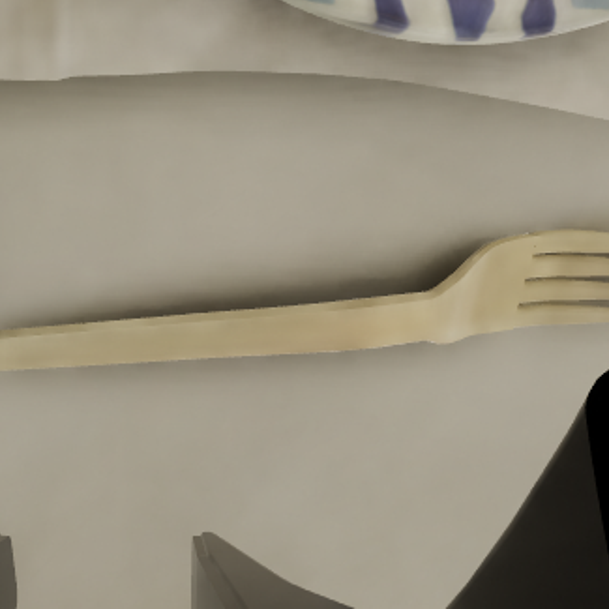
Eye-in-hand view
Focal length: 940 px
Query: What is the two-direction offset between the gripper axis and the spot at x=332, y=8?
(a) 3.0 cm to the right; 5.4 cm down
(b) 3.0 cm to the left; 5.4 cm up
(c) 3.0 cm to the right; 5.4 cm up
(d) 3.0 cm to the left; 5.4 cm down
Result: c
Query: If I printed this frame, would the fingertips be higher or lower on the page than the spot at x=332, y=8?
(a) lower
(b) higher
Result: a
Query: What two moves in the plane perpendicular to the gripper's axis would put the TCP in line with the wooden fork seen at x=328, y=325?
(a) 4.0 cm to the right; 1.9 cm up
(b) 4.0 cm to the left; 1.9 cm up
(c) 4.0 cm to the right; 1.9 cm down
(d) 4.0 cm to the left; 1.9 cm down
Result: c
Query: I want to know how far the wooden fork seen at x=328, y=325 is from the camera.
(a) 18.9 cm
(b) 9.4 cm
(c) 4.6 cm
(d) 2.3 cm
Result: a
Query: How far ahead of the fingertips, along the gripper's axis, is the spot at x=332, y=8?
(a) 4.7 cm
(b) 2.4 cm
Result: a
